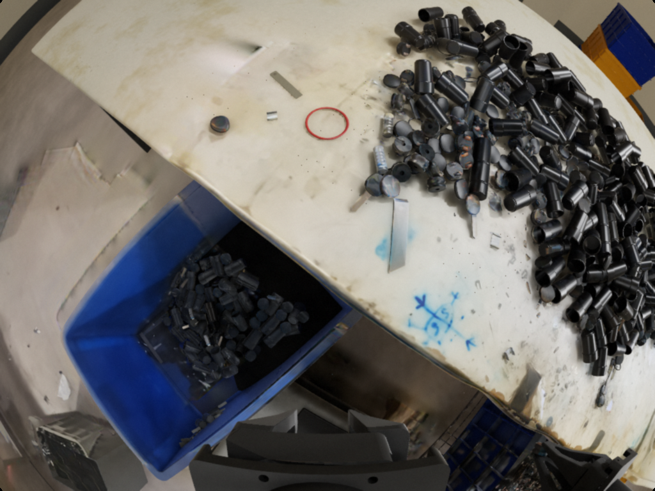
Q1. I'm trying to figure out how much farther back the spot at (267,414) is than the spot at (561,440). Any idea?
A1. 49.4 centimeters

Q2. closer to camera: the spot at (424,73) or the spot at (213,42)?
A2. the spot at (424,73)

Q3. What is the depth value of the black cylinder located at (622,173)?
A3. 26.0 centimeters

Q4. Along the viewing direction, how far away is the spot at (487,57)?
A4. 31.7 centimeters

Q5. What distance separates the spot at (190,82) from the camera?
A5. 30.2 centimeters

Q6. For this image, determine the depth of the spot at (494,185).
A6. 29.4 centimeters

